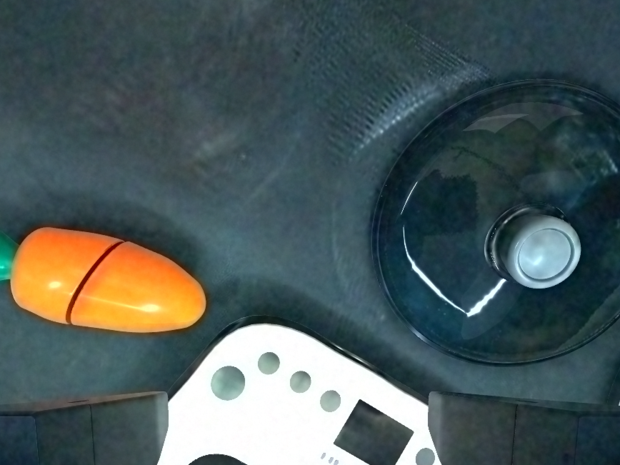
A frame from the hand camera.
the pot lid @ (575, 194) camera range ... 23.6 cm
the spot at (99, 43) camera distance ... 22.6 cm
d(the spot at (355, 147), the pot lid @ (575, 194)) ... 8.3 cm
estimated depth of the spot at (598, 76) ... 24.2 cm
